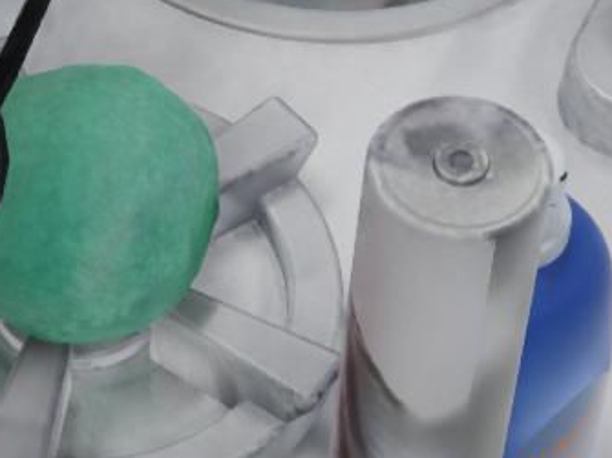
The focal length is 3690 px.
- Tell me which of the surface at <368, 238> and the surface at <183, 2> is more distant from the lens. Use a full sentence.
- As for the surface at <368, 238> and the surface at <183, 2>, the farther away is the surface at <183, 2>.
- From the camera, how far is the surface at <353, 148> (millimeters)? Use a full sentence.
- From the viewpoint of this photo, the surface at <353, 148> is 953 millimeters away.
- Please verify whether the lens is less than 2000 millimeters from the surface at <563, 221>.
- Yes
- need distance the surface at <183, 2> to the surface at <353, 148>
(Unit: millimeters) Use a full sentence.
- The vector from the surface at <183, 2> to the surface at <353, 148> has a length of 65 millimeters.
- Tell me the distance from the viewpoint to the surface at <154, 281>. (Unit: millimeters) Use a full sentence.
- Looking through the camera, the surface at <154, 281> is about 860 millimeters away.
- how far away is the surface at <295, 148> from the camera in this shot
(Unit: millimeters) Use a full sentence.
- From the lens, the surface at <295, 148> is about 920 millimeters away.
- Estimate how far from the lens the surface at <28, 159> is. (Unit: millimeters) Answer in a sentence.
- The distance between the camera and the surface at <28, 159> comes out to 856 millimeters.
